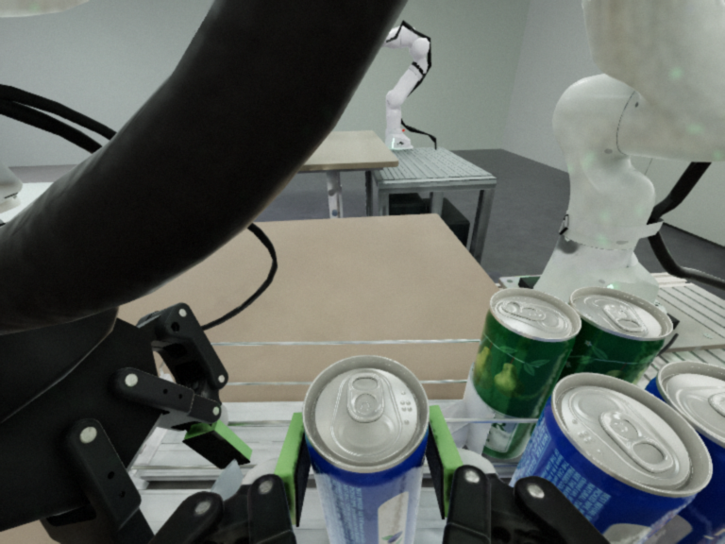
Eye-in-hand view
In the wrist camera image, the vertical offset of the green beverage can at (519,370) from the gripper's pointing line is 8 millimetres up.
Along the camera's viewing axis, the green beverage can at (519,370) is 185 millimetres out.
Compared with the fingertips, the green beverage can at (519,370) sits off to the side by 95 millimetres to the right.
